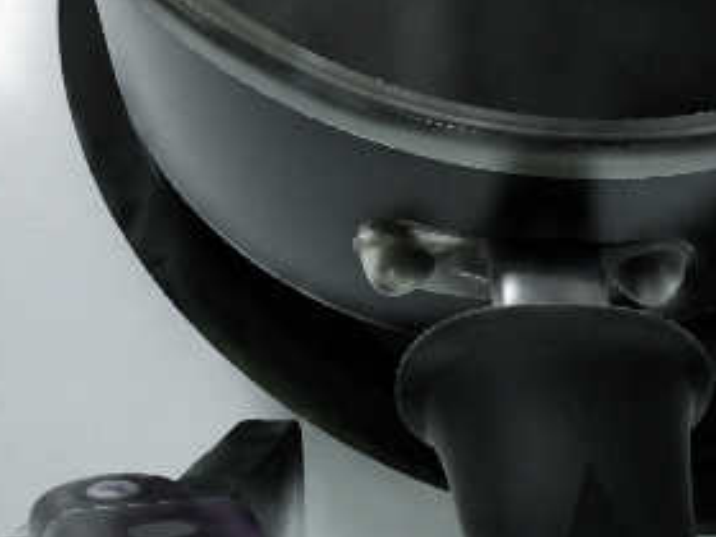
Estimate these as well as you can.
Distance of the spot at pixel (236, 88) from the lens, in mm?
About 162 mm from the camera.
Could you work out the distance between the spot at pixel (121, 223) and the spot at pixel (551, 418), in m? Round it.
I get 0.12 m.
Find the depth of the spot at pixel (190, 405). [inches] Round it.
That's 9 in.
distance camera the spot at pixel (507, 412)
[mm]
130 mm from the camera.
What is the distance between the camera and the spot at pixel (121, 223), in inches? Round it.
I'd say 9 in.
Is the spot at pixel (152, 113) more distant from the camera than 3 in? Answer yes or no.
yes
